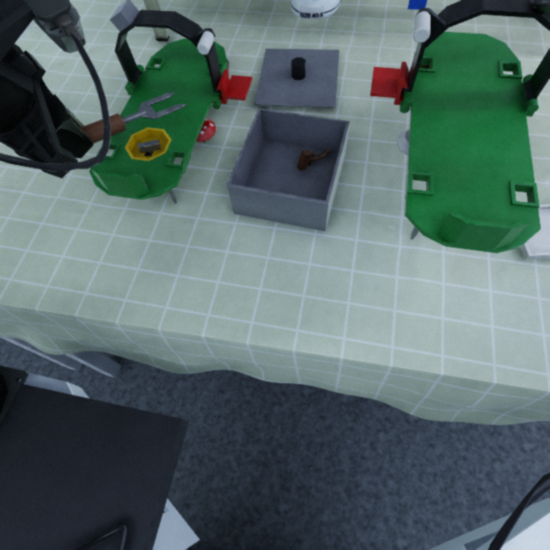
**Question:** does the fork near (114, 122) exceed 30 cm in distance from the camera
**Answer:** yes

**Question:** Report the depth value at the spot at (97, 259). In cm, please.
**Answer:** 44.1

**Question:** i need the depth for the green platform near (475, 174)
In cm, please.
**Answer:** 34.3

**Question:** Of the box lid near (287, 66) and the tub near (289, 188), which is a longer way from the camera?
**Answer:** box lid

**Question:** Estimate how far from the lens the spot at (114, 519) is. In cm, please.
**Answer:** 30.7

